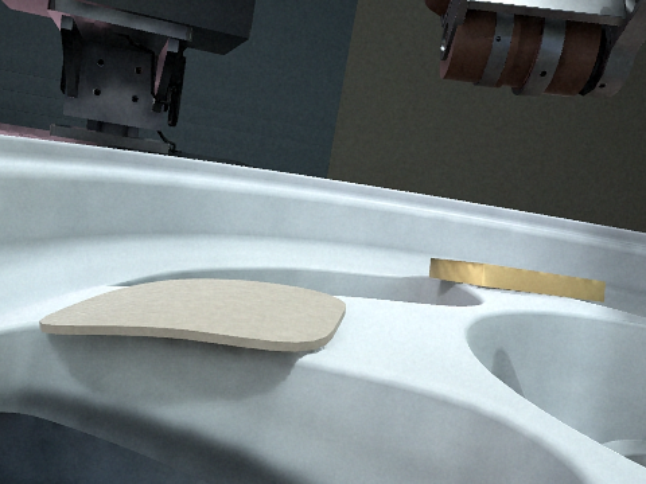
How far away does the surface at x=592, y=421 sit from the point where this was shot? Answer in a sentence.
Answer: The depth is 20.2 cm.
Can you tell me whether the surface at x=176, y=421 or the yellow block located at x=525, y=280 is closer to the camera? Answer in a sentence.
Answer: It looks like the surface at x=176, y=421 is nearer.
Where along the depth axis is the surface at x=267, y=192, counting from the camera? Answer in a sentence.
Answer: It's about 30.5 cm away.
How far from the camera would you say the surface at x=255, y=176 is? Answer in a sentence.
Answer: It's 31.5 cm away.
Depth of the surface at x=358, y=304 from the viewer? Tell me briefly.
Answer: Approximately 17.1 cm.
